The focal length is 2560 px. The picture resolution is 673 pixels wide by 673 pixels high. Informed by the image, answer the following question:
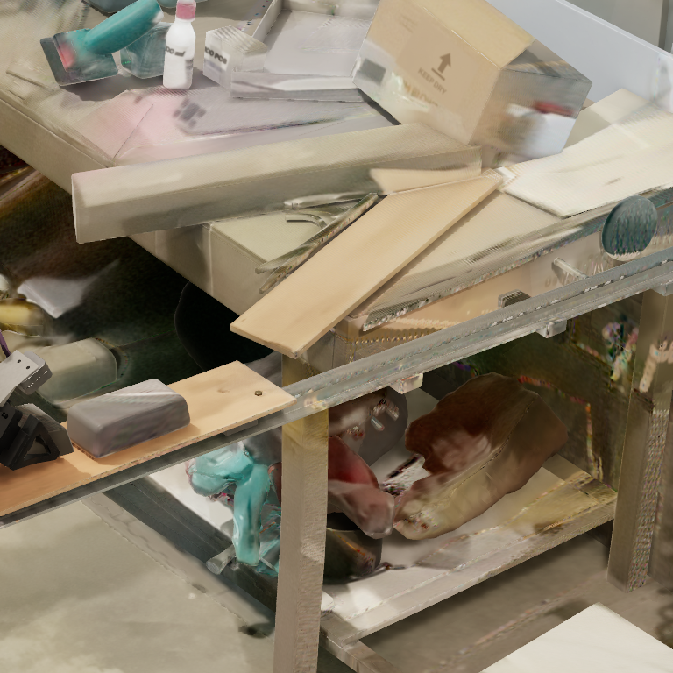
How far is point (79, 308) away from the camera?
4.61 metres

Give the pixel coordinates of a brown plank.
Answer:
[326,292]

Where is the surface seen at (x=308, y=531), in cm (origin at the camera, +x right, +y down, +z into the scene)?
(-4.1, 28.8, 378.4)

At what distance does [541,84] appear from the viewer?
3896mm

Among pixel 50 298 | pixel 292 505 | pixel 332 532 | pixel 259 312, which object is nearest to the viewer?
pixel 259 312

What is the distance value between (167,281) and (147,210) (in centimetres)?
99.6

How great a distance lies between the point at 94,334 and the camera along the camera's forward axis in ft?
15.27

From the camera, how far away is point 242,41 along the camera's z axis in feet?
13.55

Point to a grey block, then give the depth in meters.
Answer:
(129,415), 3.205 meters

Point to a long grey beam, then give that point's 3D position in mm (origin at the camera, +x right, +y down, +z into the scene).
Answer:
(184, 197), at (-221, -202, 3726)

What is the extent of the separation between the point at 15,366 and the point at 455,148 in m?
1.01

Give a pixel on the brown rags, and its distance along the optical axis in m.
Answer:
(476, 456), 4.280 m

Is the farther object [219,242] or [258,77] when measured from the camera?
[258,77]

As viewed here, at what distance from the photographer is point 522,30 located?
12.744 ft

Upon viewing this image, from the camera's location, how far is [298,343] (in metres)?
3.45

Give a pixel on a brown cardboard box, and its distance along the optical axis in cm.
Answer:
(432, 74), 395.8 cm

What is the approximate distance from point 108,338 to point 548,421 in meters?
0.86

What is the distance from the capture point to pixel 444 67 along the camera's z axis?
3.94m

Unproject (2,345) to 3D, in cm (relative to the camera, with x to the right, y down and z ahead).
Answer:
(-40.6, 1.1, 310.9)

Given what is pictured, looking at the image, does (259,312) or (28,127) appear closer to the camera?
(259,312)

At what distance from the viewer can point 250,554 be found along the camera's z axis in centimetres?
406.5

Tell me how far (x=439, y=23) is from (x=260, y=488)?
785 mm

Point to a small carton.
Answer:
[225,43]
